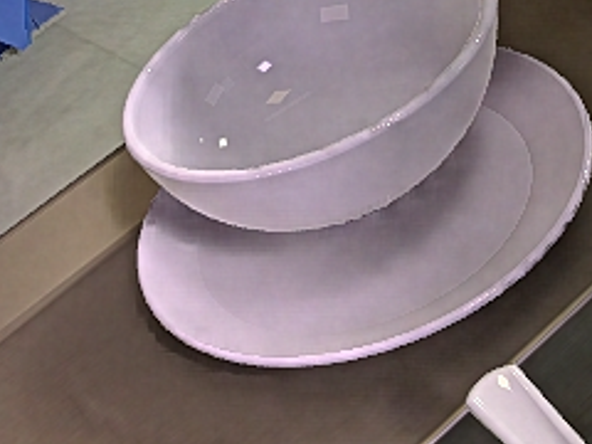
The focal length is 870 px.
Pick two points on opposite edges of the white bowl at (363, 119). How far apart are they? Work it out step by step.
Actual size ≈ 10.3 cm
Edge pixels: (153, 177), (498, 5)
Size in pixels = √((498 − 153)² + (177 − 5)²) = 385 px
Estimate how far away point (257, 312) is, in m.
0.26
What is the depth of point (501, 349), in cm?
22.1
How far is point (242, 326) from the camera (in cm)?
25.1
